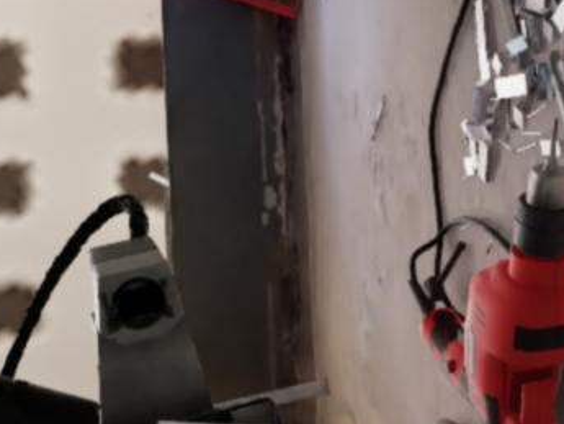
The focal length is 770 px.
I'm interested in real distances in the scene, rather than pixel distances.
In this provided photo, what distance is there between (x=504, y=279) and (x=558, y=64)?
0.160m

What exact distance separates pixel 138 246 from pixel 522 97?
0.404m

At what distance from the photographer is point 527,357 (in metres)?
0.535

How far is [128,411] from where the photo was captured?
335mm

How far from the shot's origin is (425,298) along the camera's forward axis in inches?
31.03

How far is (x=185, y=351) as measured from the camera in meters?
0.336

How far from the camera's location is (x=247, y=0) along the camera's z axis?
1.555m

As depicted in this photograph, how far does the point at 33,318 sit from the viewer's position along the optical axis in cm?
44.7

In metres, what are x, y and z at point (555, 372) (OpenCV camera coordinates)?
(0.201, 0.118, 0.576)

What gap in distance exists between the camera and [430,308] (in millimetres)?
775

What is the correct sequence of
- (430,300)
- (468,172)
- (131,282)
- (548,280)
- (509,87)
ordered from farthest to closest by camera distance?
(430,300) > (468,172) > (509,87) > (548,280) > (131,282)

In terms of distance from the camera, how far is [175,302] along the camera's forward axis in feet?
1.031

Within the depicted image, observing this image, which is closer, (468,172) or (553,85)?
(553,85)

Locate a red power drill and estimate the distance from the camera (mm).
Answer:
[533,344], 530 mm

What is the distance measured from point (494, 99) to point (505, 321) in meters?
0.207

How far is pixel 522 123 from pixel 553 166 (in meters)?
0.137

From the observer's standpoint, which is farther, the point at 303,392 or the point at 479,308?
the point at 303,392

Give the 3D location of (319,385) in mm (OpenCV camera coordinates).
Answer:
(71, 329, 1475)
